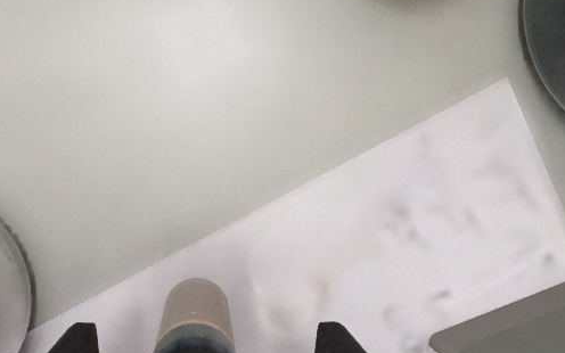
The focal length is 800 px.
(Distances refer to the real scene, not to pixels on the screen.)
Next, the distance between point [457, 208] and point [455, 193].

Approximately 0.004 meters

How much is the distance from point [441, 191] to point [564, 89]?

Approximately 0.033 meters

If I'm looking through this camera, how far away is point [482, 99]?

Approximately 0.183 meters

